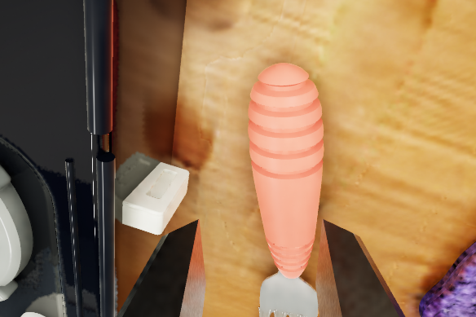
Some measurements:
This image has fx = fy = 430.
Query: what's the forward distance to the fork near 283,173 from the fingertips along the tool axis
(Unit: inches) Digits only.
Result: 1.1
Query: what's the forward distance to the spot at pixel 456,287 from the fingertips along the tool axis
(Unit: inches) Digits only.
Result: 1.0
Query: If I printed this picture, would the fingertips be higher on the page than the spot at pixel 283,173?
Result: no
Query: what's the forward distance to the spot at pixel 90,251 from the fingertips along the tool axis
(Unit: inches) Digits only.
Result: 0.6
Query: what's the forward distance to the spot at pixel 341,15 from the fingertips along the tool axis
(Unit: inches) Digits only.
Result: 1.8
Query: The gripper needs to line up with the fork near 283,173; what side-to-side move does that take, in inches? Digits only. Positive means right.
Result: 0.3
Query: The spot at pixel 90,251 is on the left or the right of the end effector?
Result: left
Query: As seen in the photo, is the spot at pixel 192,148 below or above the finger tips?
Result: above
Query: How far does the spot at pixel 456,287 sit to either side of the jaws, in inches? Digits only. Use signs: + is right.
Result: 2.9
